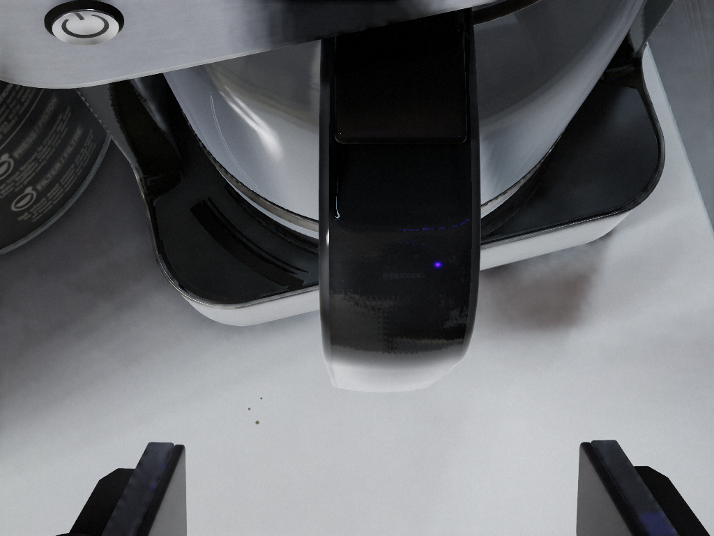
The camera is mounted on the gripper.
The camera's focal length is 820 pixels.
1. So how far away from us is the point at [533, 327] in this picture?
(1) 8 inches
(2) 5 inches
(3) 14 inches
(3) 14 inches
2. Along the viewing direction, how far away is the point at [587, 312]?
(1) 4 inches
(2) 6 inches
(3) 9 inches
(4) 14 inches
(4) 14 inches
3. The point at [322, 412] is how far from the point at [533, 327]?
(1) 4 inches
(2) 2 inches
(1) 4 inches
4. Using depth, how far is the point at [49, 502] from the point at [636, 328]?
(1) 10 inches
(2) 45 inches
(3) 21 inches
(1) 10 inches
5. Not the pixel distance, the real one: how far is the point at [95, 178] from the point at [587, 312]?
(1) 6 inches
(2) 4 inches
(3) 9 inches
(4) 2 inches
(3) 9 inches
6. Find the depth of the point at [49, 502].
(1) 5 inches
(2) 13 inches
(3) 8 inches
(2) 13 inches
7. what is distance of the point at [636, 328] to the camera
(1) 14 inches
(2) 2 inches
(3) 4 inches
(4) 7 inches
(1) 14 inches
